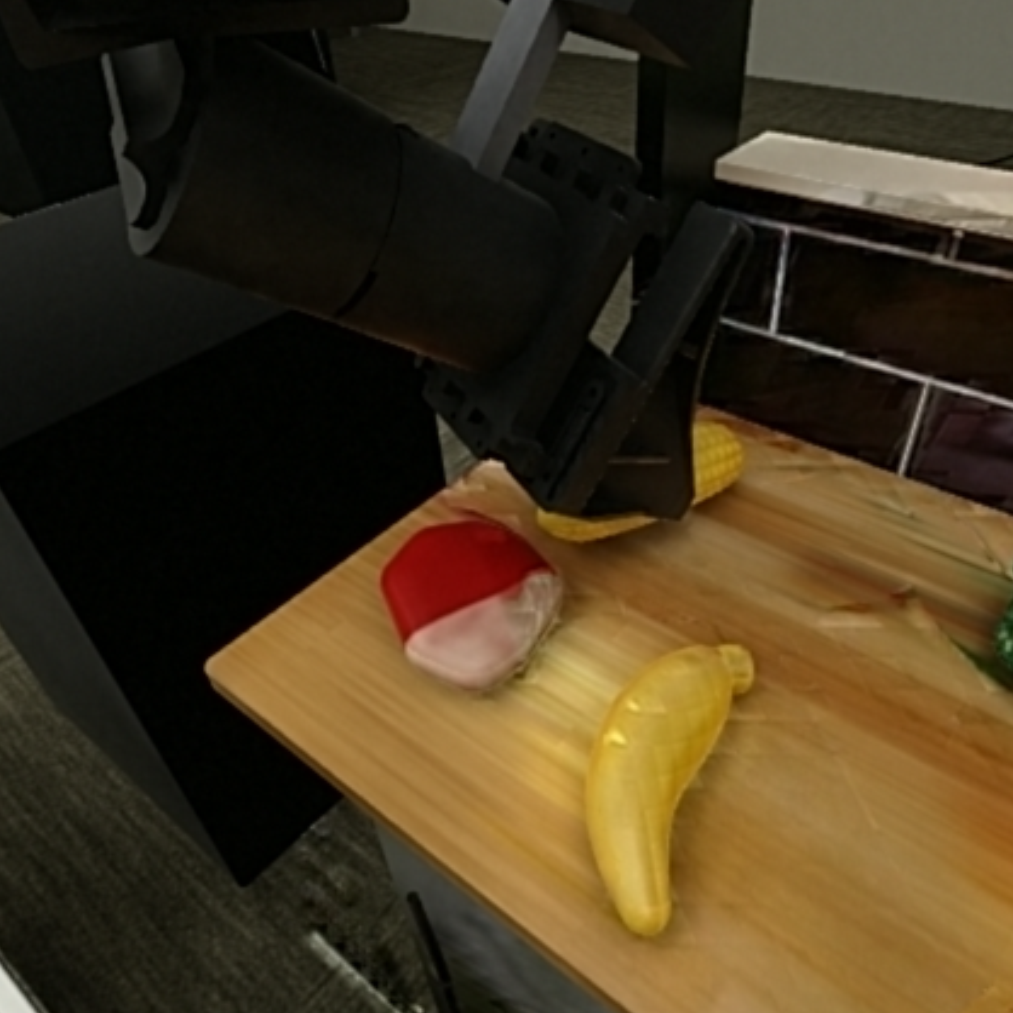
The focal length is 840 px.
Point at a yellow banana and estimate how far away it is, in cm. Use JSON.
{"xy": [633, 813], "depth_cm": 22.3}
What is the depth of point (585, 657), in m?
0.296
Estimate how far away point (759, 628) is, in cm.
30.2
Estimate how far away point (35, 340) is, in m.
0.583
